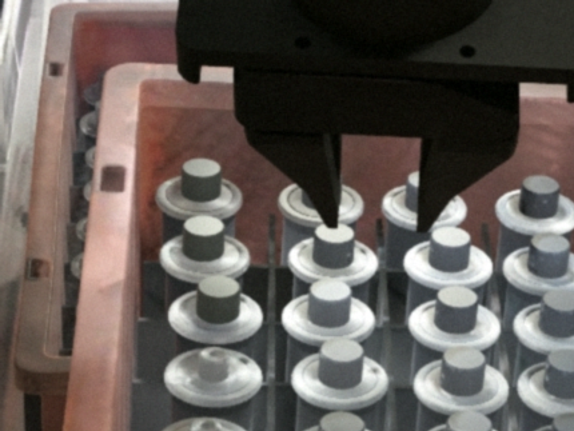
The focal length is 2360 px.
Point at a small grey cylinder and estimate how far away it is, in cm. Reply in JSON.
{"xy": [226, 295], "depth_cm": 81.3}
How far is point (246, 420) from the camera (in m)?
0.795
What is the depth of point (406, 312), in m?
0.881
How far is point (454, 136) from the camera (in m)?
0.592
